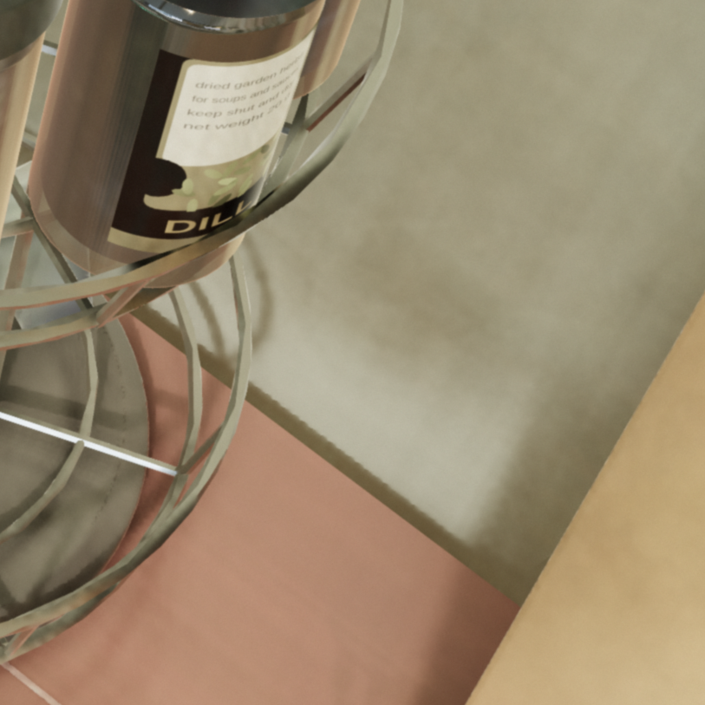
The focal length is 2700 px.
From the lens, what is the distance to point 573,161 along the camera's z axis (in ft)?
1.804

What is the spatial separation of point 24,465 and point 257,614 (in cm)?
6.4

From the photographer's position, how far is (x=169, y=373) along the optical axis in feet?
2.153

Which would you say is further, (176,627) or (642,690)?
(176,627)

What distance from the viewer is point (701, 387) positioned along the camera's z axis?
43.1 cm

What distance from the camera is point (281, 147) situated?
0.604 metres

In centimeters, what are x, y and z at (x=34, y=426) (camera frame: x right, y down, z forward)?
(-7.2, 1.7, 61.0)

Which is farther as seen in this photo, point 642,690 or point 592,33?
point 592,33

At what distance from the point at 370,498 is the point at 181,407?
0.051 meters

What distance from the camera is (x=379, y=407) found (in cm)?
64.3

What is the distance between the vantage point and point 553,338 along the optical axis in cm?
58.8

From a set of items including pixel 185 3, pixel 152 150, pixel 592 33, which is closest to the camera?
pixel 185 3

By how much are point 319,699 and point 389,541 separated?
0.156 ft

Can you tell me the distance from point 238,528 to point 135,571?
2.8cm

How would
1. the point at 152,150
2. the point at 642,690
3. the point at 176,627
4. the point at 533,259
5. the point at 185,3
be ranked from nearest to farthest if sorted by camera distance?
the point at 185,3 → the point at 152,150 → the point at 642,690 → the point at 533,259 → the point at 176,627

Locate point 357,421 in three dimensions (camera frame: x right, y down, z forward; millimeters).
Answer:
(1, 17, 651)

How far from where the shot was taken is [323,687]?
2.022 feet

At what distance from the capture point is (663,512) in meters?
0.453

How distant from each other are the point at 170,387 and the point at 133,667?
7.8 centimetres

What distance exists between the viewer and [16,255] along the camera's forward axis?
1.829 feet

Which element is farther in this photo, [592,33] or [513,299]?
[513,299]

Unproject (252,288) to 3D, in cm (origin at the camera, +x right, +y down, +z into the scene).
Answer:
(-2.4, -1.5, 64.4)

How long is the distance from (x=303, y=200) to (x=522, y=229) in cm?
6.2
